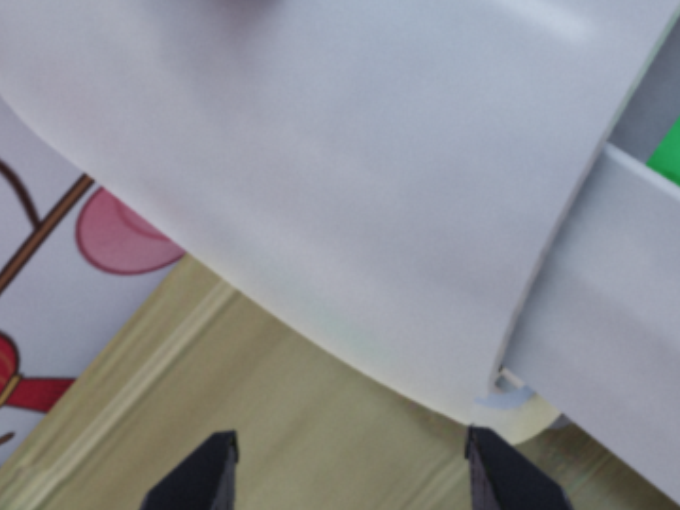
Seen from the wrist camera, the surface at 257,475 is offset from the fingertips by 3.3 centimeters left.
Seen from the wrist camera, the surface at 99,167 is offset from the fingertips by 5.6 centimeters left.
The surface at 99,167 lies at roughly 18.9 centimeters from the camera.
Projected onto the approach axis, the distance from the fingertips to the surface at 257,475 comes to 14.8 centimeters.
